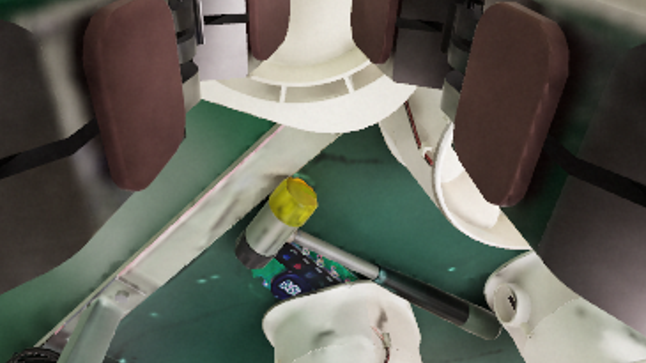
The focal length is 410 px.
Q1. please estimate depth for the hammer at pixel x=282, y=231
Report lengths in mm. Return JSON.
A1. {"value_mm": 308}

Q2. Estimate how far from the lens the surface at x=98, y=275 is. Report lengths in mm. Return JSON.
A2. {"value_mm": 384}

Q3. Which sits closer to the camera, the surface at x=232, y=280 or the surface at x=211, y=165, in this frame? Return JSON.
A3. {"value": "surface at x=211, y=165"}

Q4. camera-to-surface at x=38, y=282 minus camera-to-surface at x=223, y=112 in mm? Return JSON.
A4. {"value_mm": 94}

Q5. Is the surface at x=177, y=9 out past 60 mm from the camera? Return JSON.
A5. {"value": true}

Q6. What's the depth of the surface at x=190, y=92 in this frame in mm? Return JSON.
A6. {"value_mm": 94}

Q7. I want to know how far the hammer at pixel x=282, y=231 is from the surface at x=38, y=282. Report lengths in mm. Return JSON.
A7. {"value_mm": 255}

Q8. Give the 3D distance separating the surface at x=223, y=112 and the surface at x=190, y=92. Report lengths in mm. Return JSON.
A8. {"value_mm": 204}

